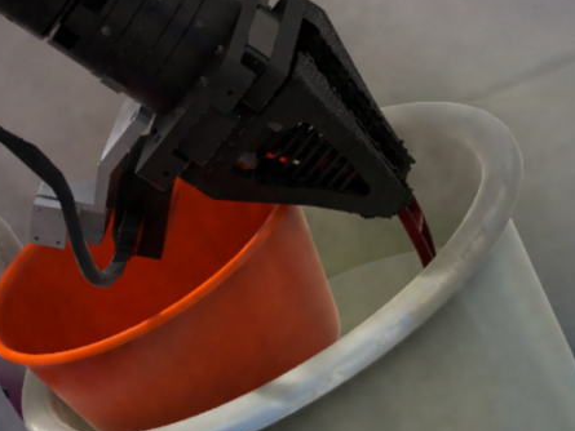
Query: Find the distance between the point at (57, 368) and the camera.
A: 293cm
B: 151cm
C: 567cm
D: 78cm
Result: D
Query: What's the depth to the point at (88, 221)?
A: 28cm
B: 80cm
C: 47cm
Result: B
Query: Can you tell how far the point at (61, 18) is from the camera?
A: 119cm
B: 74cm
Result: B
